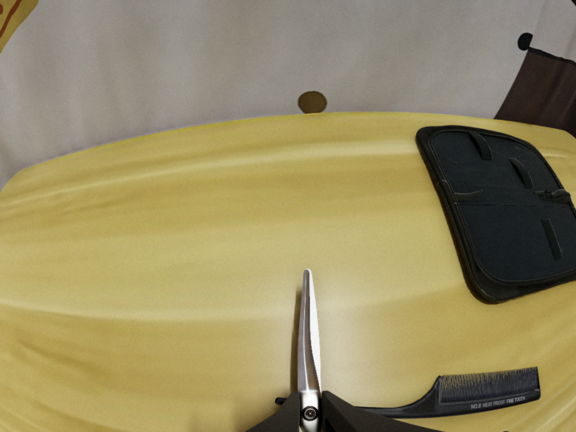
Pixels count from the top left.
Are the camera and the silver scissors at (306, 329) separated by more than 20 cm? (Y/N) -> N.
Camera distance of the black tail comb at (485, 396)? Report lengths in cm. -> About 11.4 cm.
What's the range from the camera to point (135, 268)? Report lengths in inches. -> About 6.8 in.
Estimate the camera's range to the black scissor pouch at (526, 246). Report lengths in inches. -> About 6.7 in.
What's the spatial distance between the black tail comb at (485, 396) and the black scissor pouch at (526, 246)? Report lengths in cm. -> About 13.4 cm.
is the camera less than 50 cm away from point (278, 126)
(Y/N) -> Y.
